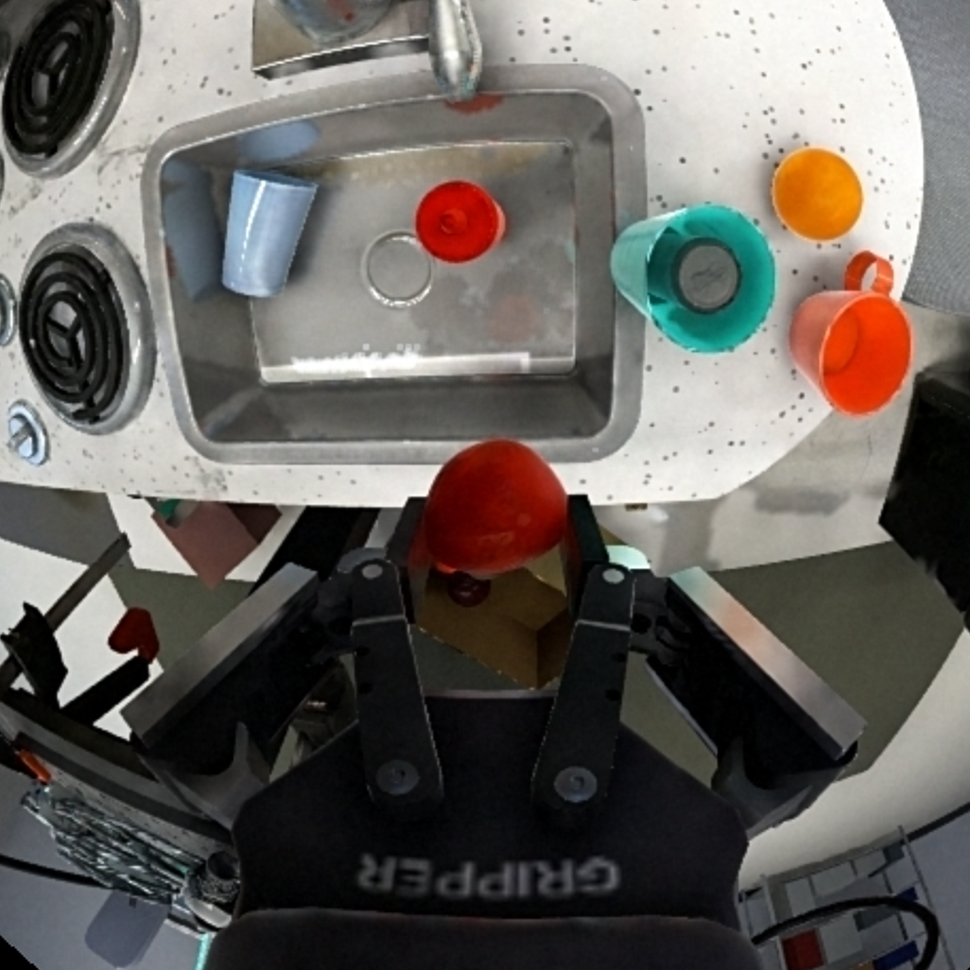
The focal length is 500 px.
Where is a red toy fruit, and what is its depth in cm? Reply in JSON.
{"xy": [470, 501], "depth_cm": 13.1}
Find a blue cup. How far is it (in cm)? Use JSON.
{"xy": [257, 245], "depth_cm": 23.2}
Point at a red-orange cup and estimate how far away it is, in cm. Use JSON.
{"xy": [854, 349], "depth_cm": 21.1}
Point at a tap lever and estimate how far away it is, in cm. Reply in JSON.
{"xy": [446, 5], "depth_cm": 13.6}
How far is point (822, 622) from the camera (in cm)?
100.6
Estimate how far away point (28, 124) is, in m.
0.16
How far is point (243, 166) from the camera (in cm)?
23.9
